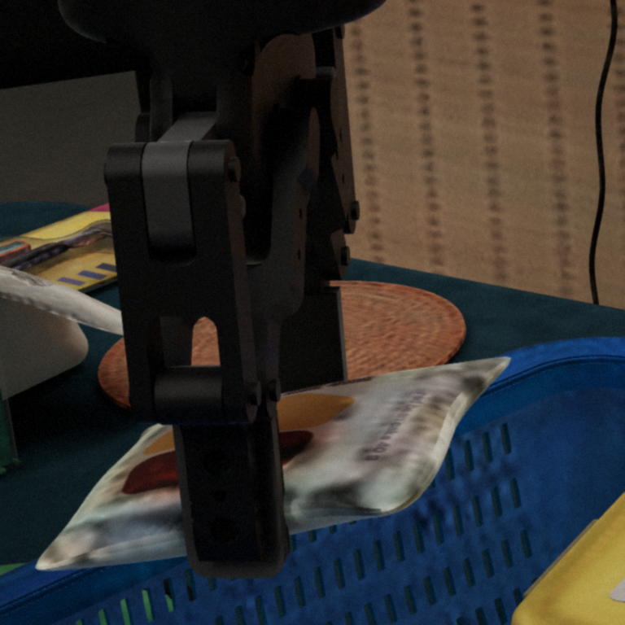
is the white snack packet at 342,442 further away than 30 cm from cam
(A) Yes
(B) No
(A)
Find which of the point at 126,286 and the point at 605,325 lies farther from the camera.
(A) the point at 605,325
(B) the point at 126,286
(A)
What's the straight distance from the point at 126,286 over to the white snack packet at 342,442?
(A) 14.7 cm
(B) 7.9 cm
(B)
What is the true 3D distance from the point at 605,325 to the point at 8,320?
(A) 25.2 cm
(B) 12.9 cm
(A)
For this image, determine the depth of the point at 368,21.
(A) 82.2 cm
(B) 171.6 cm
(B)
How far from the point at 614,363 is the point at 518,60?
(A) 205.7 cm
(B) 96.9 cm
(B)
